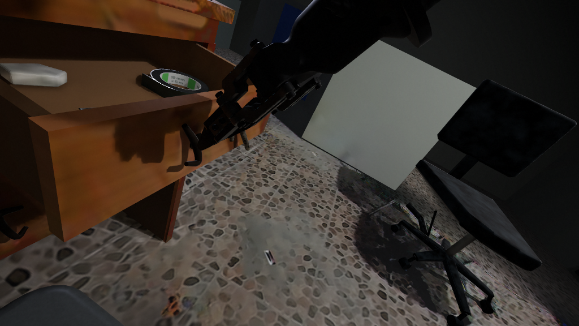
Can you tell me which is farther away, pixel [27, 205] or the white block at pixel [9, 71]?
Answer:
Pixel [27, 205]
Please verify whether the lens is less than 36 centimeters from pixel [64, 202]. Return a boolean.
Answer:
True
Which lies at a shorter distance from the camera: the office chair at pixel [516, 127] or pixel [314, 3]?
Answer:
Pixel [314, 3]
